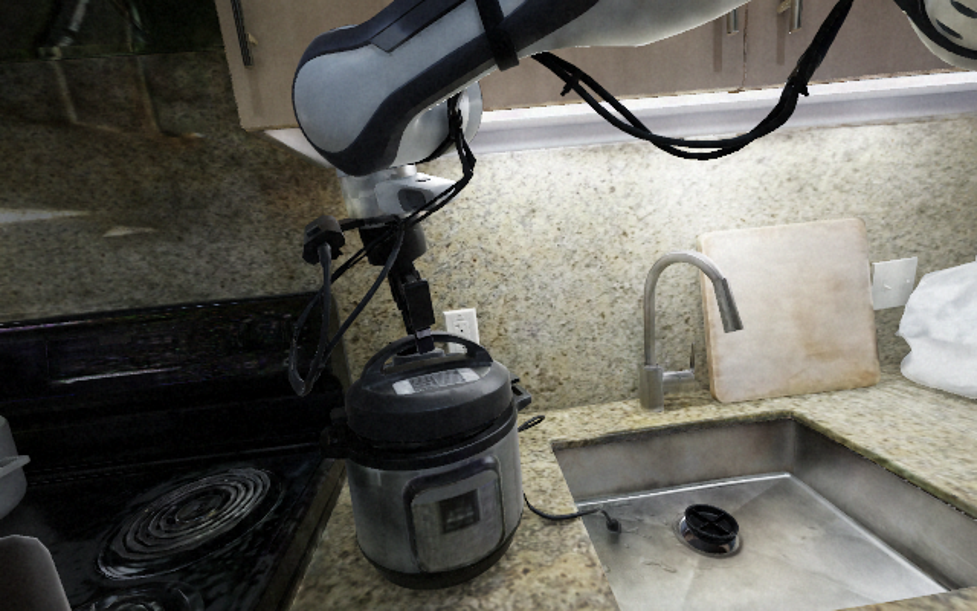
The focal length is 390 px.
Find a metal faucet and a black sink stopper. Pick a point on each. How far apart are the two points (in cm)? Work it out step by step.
Metal faucet: at (663, 379), depth ≈ 84.5 cm
Black sink stopper: at (712, 521), depth ≈ 71.0 cm
Offset in the image plane ≈ 23.5 cm
Depth offset = 84.5 - 71.0 = 13.5 cm
Distance = √(offset in the image plane² + depth offset²) = √(23.5² + 13.5²) = 27.1 cm
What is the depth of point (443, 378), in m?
0.504
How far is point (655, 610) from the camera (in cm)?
58.6
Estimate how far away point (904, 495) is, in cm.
62.0
